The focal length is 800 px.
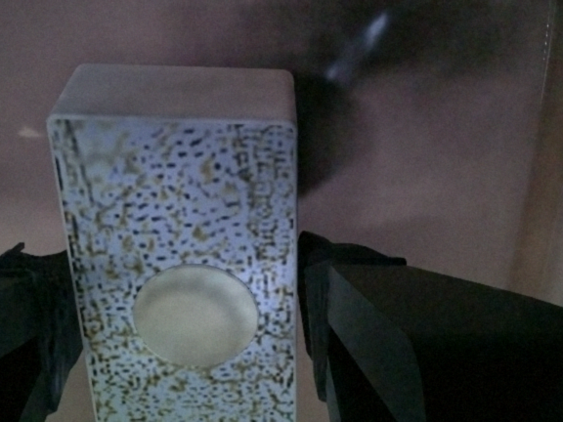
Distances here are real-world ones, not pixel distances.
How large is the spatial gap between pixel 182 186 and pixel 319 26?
0.155 feet

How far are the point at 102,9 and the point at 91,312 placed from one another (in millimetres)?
55

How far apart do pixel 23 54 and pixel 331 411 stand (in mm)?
86

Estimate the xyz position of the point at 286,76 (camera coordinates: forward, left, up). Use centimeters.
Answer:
(12.9, -0.1, 2.2)

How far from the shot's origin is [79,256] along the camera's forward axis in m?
0.12

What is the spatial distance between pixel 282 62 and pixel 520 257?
67 mm

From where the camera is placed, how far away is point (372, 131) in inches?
6.25

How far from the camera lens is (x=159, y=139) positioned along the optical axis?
4.51 inches

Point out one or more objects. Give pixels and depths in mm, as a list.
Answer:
- white sushi rice block (209,240): 123 mm

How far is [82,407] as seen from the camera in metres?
0.20

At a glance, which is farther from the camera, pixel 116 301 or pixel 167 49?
pixel 167 49

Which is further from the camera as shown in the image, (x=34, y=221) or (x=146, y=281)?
(x=34, y=221)

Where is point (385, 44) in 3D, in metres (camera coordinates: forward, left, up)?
(0.150, -0.019, 0.031)

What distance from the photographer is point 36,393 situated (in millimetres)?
123

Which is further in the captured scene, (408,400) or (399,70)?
(399,70)

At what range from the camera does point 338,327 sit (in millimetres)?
112

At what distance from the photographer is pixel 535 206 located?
0.543 ft

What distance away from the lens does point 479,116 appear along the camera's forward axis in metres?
0.16
